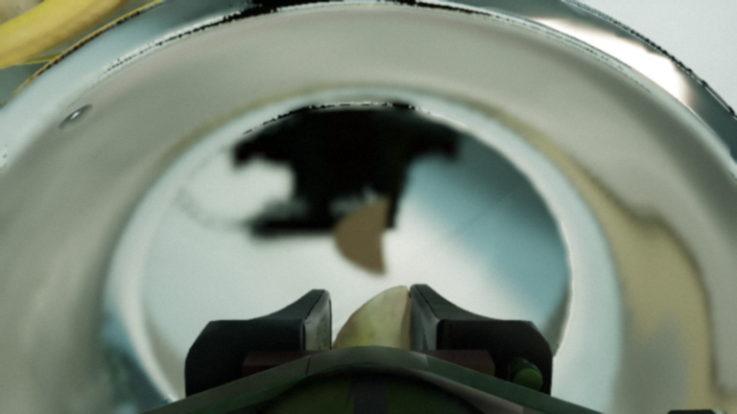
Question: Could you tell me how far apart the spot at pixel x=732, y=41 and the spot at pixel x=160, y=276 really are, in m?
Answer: 0.245 metres

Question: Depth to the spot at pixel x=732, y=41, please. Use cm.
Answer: 19.3 centimetres

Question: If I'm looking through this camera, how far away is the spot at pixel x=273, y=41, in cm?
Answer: 15.1 centimetres

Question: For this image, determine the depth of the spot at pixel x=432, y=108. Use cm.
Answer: 19.4 centimetres

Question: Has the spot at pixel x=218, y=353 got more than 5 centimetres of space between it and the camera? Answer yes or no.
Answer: Yes

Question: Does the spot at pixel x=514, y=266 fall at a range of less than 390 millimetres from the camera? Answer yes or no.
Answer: Yes

